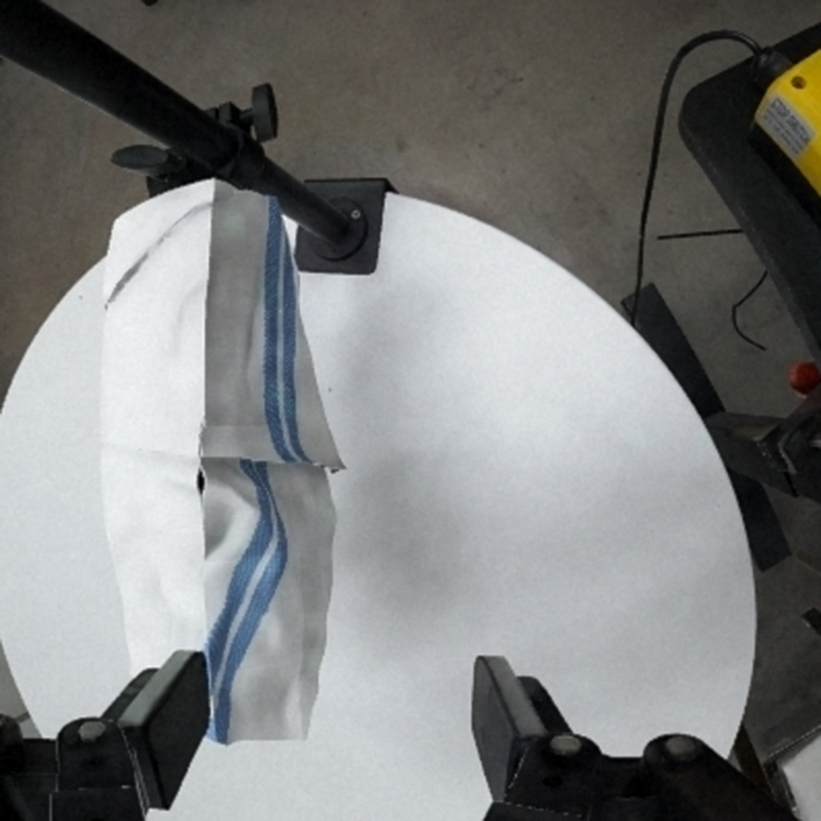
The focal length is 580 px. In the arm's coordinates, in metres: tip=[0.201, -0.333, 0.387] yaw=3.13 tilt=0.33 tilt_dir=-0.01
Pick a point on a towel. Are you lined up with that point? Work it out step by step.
Towel: pixel (176, 302)
Spot straight below the gripper: (499, 480)
Error right in the image ≈ -0.102 m
Error up in the image ≈ 0.107 m
Image right, in the arm's axes = (cos(yaw), sin(yaw)) = (cos(3.13), sin(3.13)) = (-1.000, 0.012)
Image up, in the arm's axes = (-sin(yaw), cos(yaw)) = (-0.012, -1.000)
Move = error right × image right + error up × image up = -0.102 × (-1.000, 0.012) + 0.107 × (-0.012, -1.000) = (0.101, -0.108) m
New position = tip + move = (0.201, -0.333) + (0.101, -0.108) = (0.302, -0.441) m
Distance to move = √(0.101² + (-0.108)²) = 0.148 m
Lined up (within 0.02 m)? 0.148 ≥ 0.02, so no
